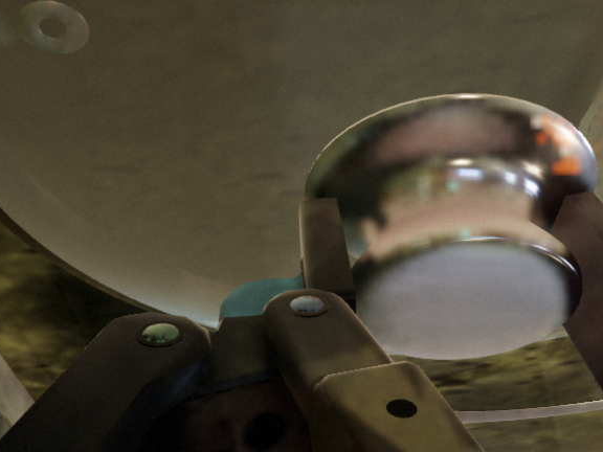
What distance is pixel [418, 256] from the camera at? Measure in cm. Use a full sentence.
Pixel [418, 256] appears at a camera distance of 14.0 cm.

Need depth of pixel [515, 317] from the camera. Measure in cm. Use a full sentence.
Pixel [515, 317] lies at roughly 15.4 cm from the camera.

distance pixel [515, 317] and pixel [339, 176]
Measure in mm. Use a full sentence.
The Euclidean distance from pixel [515, 317] to pixel [339, 176] measures 37 mm.

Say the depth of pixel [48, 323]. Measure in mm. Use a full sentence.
Looking through the camera, pixel [48, 323] is about 372 mm away.

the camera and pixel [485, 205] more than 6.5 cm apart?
Yes.

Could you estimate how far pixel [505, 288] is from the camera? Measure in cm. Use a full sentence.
The camera is separated from pixel [505, 288] by 14.6 cm.

